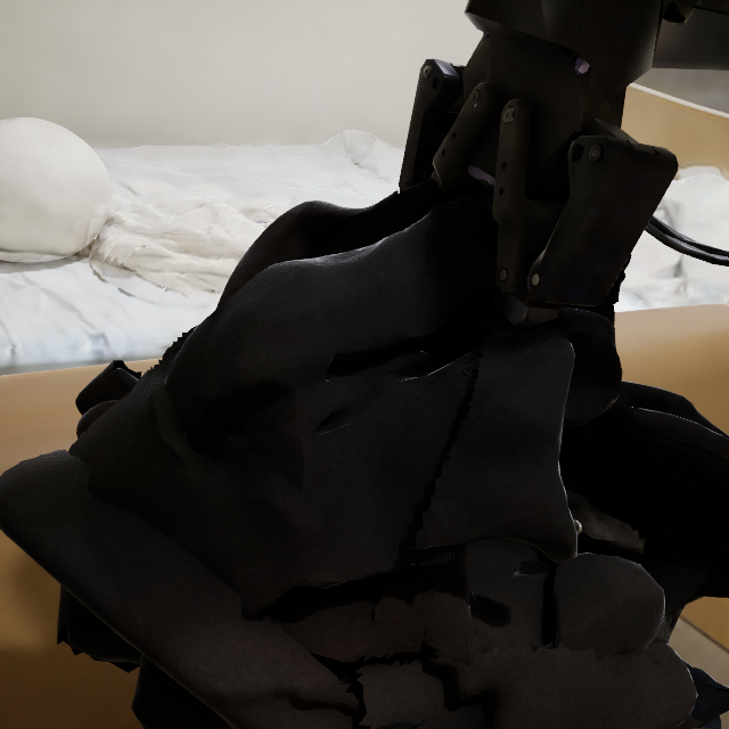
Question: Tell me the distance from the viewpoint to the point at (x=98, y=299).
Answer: About 1515 mm

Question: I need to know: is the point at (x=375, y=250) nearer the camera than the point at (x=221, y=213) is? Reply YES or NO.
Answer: YES

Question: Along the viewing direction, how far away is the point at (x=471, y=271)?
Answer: About 314 mm

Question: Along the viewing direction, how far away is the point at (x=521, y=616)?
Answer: About 330 mm

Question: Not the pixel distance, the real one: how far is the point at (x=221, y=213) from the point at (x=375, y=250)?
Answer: About 1547 mm

